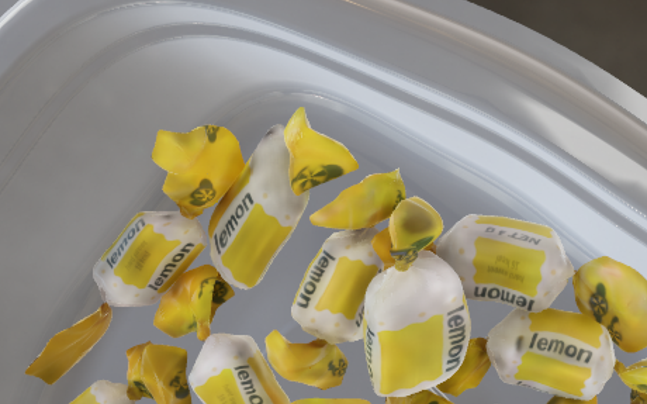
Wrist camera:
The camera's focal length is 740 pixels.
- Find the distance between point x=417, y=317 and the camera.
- 0.141 m.
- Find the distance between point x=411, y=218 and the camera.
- 0.144 m.
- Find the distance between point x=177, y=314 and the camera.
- 0.164 m.
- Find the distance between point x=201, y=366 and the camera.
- 0.157 m.
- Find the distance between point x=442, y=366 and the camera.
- 0.146 m.
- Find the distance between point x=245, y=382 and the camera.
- 0.154 m.
